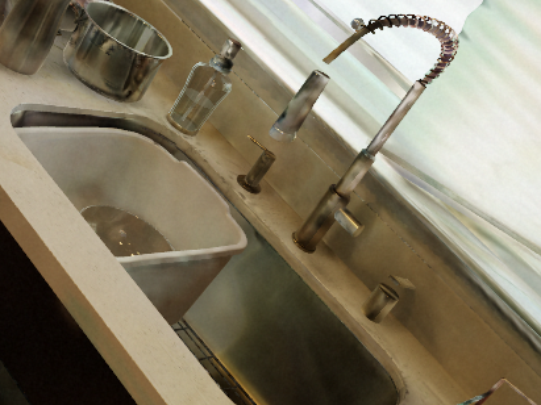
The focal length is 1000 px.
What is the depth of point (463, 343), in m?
1.594
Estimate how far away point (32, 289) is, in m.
1.315
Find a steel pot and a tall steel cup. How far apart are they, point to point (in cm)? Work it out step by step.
Steel pot: pixel (121, 71), depth: about 170.1 cm
Tall steel cup: pixel (26, 25), depth: about 157.1 cm
Difference in the image plane: about 14.4 cm
Depth difference = 170.1 - 157.1 = 13.0 cm
Straight-line distance = sqrt(difference in the image plane^2 + depth difference^2) = sqrt(14.4^2 + 13.0^2) = 19.4 cm
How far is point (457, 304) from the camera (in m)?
1.600
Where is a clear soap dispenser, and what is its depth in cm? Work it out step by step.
Location: (198, 107)
Edge pixels: (179, 131), (217, 70)
Size in the image = sqrt((217 - 179)^2 + (131 - 70)^2) = 72 px
True size: about 13.1 cm
Depth = focal length * true size / size in the image = 1000 * 13.1 / 72 = 181.9 cm
